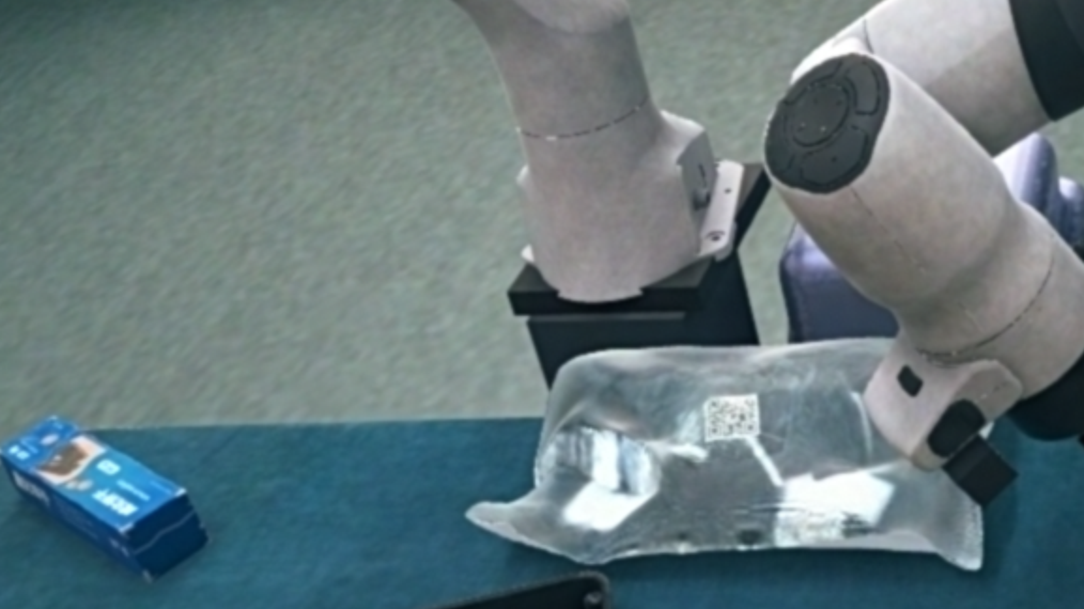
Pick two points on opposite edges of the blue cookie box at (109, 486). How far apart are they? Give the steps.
Actual size ~ 7.4 cm
Edge pixels: (77, 535), (129, 456)
Apparent size = sqrt((129 - 77)**2 + (535 - 456)**2) = 95 px
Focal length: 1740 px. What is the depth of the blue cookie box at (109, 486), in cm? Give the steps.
Depth = focal length * actual size / apparent size = 1740 * 7.4 / 95 = 135.5 cm
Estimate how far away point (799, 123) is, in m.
0.79
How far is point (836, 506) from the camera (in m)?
1.07
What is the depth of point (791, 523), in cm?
107.8
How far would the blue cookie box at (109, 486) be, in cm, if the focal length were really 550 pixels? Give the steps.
Depth = focal length * actual size / apparent size = 550 * 7.4 / 95 = 42.8 cm
